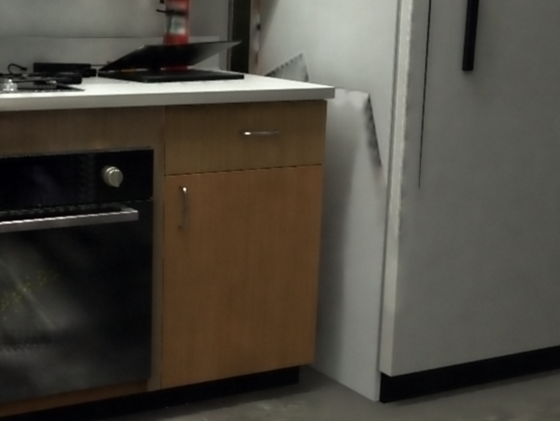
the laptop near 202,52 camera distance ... 2.99 meters
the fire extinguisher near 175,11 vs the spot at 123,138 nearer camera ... the spot at 123,138
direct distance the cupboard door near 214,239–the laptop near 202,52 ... 0.59 meters
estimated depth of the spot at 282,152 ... 2.79 meters
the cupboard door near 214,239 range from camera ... 2.73 meters
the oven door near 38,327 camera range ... 2.47 meters
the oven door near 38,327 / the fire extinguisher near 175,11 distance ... 1.09 meters
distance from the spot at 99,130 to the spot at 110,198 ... 0.16 meters
